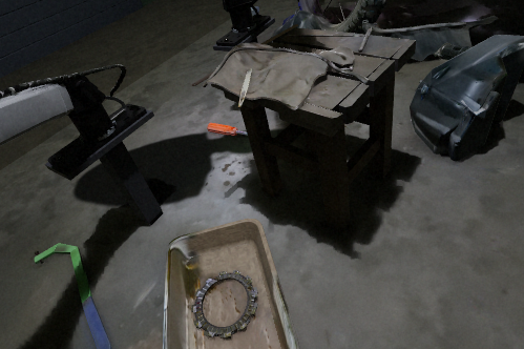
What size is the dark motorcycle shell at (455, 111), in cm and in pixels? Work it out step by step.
Physical span ≈ 27.4 cm
Edge pixels: (438, 154), (485, 40)
Span in pixels = √((485 - 438)² + (154 - 40)²) = 123 px
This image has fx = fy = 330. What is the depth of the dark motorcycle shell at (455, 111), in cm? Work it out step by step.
Distance = focal length · physical span / span in pixels = 330 · 27.4 / 123 = 73.5 cm
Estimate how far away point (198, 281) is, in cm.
65.9
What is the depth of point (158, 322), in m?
0.613
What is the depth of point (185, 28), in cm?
198.9
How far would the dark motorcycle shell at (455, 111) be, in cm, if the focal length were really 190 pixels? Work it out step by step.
Distance = focal length · physical span / span in pixels = 190 · 27.4 / 123 = 42.3 cm
